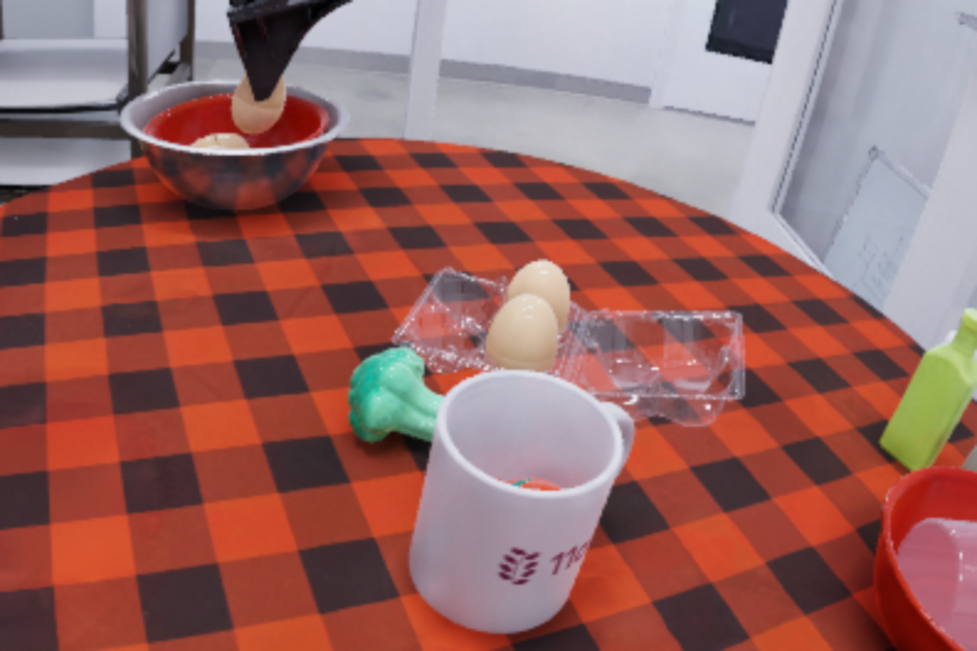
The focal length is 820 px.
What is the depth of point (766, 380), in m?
0.564
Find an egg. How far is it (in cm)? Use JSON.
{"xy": [524, 316], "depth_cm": 48.2}
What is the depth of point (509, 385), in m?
0.376
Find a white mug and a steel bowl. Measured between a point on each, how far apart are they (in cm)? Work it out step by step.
White mug: at (465, 558), depth ≈ 34.0 cm
Steel bowl: at (218, 188), depth ≈ 64.4 cm
Offset across the image ≈ 27.7 cm
Depth offset = 64.4 - 34.0 = 30.4 cm
Straight-line distance = √(offset across the image² + depth offset²) = √(27.7² + 30.4²) = 41.1 cm
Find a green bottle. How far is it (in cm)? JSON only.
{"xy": [916, 420], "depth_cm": 47.9}
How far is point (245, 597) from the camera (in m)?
0.368
